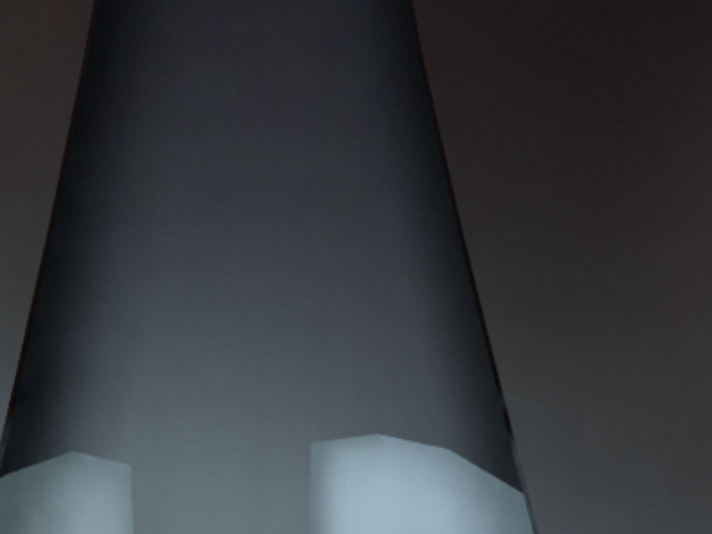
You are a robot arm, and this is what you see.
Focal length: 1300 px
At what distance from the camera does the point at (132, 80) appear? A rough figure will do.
Looks like 10cm.
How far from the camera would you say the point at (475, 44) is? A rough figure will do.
The point at (475, 44) sits about 9cm away.
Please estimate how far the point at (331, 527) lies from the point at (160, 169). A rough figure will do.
Somewhere around 3cm.
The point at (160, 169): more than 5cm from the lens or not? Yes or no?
Yes
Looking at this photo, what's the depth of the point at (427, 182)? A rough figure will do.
The depth is 10cm.
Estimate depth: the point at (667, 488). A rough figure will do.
Estimated at 8cm.
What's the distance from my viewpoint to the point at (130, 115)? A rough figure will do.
Estimated at 10cm.
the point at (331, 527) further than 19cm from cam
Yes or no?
No
